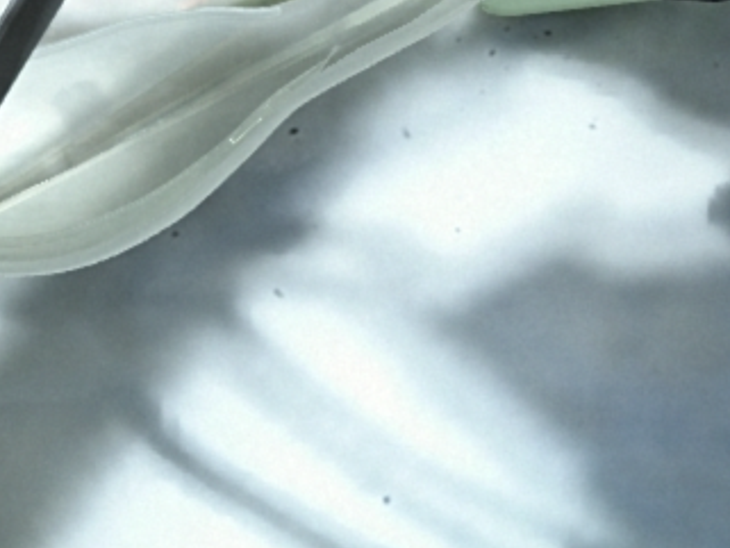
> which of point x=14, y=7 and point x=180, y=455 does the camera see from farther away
point x=180, y=455
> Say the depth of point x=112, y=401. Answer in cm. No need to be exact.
47
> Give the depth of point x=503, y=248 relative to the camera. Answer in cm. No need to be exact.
49
